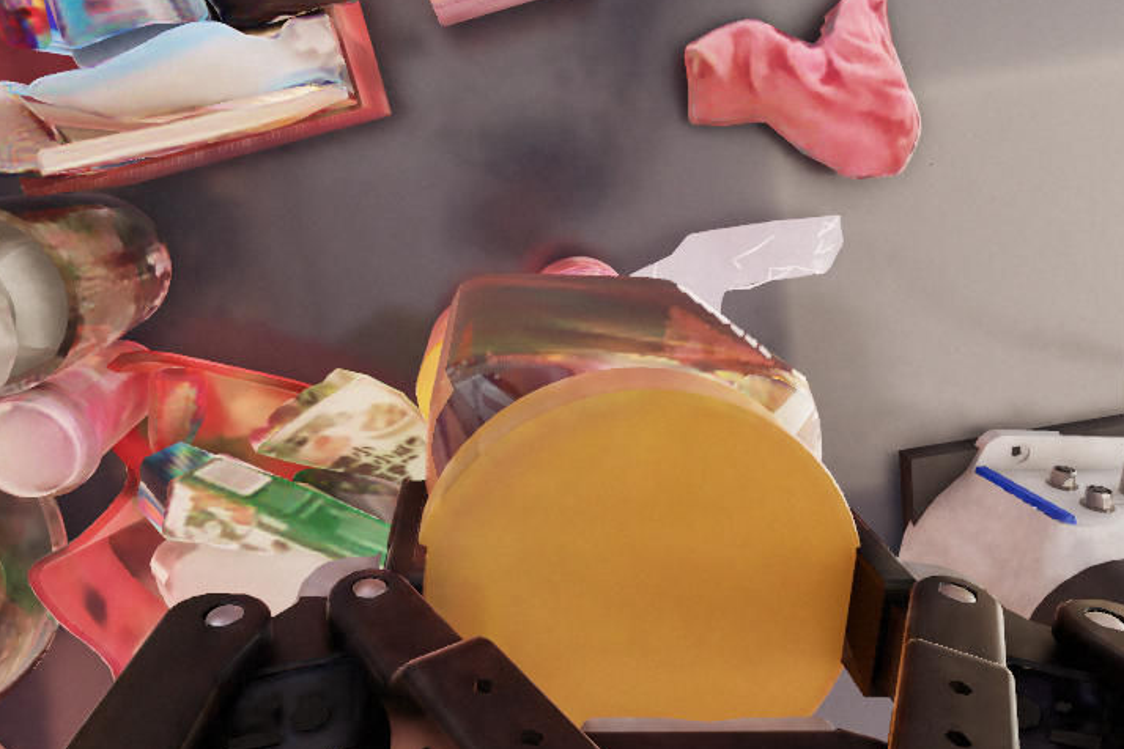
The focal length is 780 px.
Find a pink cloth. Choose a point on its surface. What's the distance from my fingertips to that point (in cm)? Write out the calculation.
Where the fingertips would meet: at (610, 509), depth ≈ 16.7 cm
Pink cloth: at (877, 128), depth ≈ 45.7 cm
Forward = object depth − fingertip depth = 45.7 − 16.7 = 29.0 cm
Right of the fingertips ≈ 18.5 cm
Down from the fingertips ≈ -14.8 cm
Distance = √(forward² + right² + down²) = √(29.0² + 18.5² + (-14.8)²) = 37.4 cm
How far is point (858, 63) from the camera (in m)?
0.453
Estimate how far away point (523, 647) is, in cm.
13.2
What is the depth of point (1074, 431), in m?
0.526
